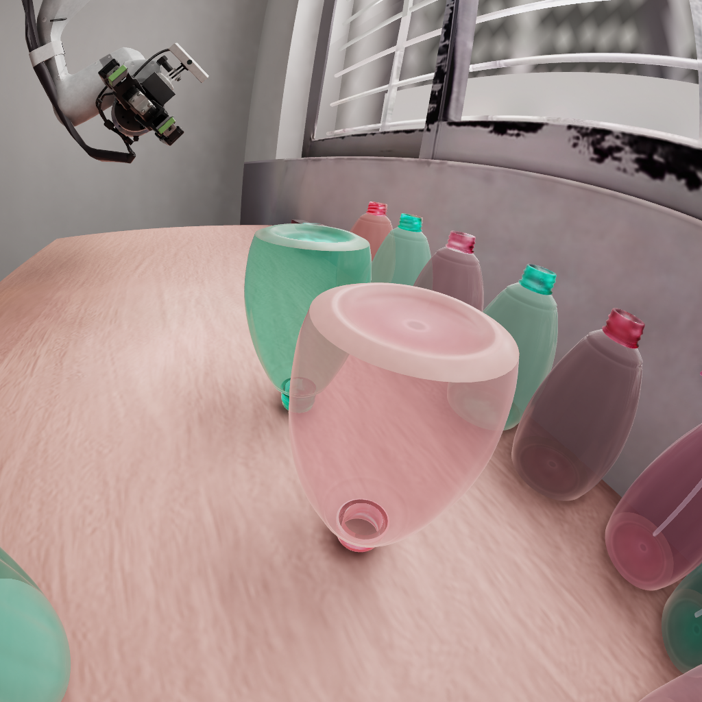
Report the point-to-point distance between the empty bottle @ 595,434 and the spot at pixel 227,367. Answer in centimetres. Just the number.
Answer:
29.6
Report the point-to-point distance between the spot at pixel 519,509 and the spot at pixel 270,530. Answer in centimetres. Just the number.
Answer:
16.3
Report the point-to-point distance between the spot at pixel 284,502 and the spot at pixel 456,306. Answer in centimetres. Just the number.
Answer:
14.8
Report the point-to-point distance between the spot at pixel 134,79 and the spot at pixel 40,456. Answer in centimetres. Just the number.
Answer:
43.7
